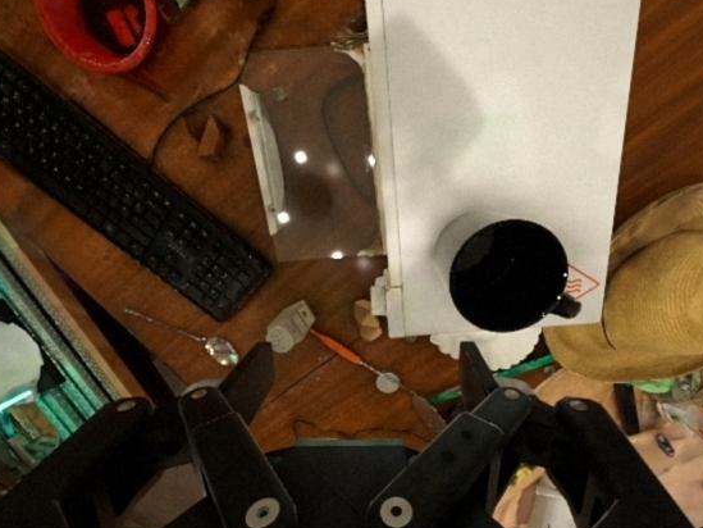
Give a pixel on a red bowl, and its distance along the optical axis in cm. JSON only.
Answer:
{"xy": [108, 16], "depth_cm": 51.4}

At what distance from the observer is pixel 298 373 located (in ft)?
1.961

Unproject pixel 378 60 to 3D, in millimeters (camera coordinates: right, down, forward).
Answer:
(26, -166, 286)

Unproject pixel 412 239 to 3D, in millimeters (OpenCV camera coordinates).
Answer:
(63, -22, 313)

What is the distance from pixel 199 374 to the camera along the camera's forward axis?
627 millimetres

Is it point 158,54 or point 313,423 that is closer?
point 158,54

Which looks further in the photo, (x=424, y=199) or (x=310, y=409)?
(x=310, y=409)

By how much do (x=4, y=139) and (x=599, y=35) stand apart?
0.760 m

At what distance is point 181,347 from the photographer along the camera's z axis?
619 millimetres

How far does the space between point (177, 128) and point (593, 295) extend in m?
0.591

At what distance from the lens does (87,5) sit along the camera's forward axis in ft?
1.658

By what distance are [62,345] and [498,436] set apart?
0.788 meters

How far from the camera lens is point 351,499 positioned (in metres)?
0.068

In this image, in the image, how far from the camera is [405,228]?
0.312 meters

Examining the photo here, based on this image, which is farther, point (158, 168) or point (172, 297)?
point (172, 297)

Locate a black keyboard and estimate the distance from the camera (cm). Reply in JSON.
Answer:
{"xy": [200, 247], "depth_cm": 54.7}

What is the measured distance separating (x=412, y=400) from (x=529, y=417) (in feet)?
1.724

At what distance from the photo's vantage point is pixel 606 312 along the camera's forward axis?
415mm

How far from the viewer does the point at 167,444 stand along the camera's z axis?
10.4cm
